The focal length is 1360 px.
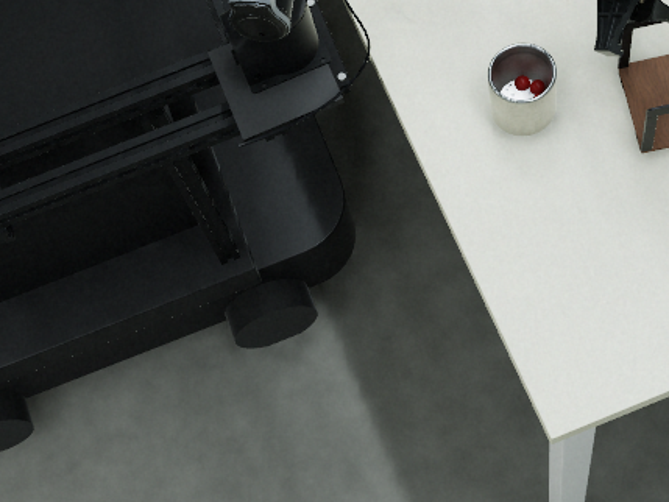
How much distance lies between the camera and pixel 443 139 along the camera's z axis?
148.0 cm

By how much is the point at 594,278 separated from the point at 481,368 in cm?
77.4

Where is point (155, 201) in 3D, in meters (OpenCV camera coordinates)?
(-0.256, -0.070, 1.934)

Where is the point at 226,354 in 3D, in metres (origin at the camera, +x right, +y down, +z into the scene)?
(-0.177, 0.170, 2.226)

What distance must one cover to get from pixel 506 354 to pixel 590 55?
0.77 m

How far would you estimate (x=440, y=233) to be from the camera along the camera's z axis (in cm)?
224.8

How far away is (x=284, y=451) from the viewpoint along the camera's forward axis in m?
2.15

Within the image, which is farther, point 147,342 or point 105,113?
point 147,342

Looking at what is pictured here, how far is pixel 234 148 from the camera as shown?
2.15m

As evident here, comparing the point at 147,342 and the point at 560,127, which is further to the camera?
the point at 147,342

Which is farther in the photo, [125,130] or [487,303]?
[125,130]

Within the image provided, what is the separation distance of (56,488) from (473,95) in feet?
3.52

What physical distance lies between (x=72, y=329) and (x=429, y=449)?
0.58m

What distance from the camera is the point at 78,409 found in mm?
2229

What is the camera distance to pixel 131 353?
7.146ft

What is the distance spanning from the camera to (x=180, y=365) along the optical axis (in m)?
2.23

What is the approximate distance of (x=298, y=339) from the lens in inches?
87.32

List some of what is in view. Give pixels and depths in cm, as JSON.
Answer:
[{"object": "metal cup", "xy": [520, 106], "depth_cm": 140.0}]
